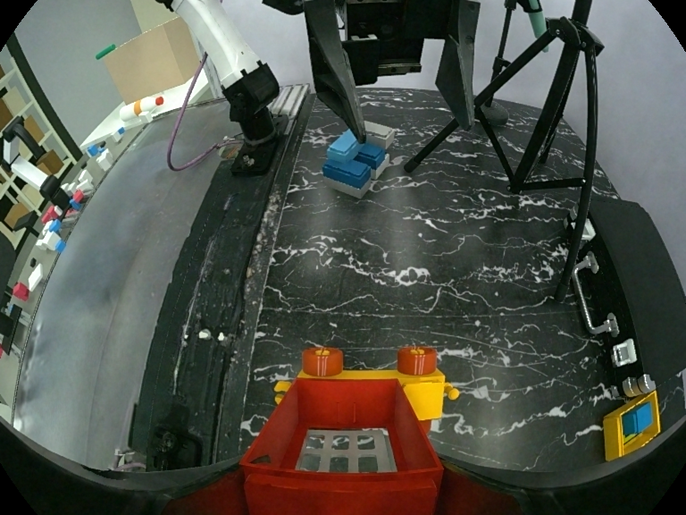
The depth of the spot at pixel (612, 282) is 23.7 cm.
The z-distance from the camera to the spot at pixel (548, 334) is 26.5 cm.
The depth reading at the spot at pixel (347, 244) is 35.6 cm.
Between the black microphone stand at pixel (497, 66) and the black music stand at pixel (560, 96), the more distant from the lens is the black microphone stand.
